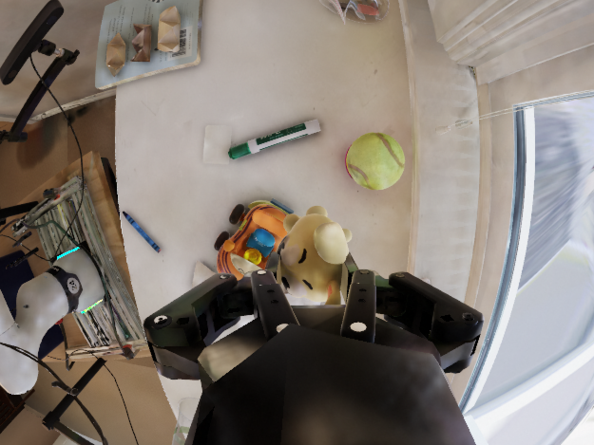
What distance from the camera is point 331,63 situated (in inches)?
12.68

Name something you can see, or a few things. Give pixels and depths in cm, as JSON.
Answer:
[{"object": "small plastic tag", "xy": [215, 156], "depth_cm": 34.8}, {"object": "green tennis ball", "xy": [385, 164], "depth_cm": 25.7}, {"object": "marker", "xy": [303, 131], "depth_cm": 32.6}]

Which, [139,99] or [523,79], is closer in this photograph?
[523,79]

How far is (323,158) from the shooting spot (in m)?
0.349

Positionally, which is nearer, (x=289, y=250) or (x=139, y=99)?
(x=289, y=250)

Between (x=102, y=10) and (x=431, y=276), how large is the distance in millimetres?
1084

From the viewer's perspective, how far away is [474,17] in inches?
6.83

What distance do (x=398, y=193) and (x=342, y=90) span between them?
156 millimetres

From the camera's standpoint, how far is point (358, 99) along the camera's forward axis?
0.332 meters

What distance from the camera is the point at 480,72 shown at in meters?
0.243

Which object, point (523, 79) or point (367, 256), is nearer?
point (523, 79)

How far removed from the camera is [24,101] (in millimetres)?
942

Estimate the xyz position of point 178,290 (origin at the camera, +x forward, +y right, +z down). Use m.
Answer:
(0.391, -0.183, 0.105)

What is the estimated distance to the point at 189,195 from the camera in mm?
361

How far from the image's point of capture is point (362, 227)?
0.366 metres

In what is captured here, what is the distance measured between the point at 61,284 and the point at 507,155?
2.618 ft

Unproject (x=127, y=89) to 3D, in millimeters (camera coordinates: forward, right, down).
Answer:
(329, -254, -199)

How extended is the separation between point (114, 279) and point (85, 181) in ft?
0.897
